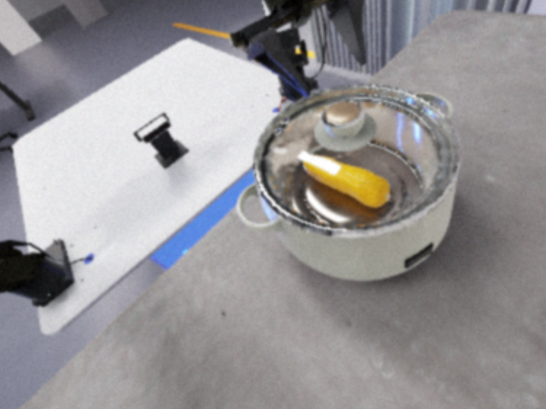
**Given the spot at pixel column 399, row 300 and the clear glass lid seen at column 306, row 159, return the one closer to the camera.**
clear glass lid seen at column 306, row 159

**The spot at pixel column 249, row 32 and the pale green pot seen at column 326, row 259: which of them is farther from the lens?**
pale green pot seen at column 326, row 259

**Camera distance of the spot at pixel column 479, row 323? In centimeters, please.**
34.3

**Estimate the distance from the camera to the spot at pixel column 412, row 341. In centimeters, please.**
35.2

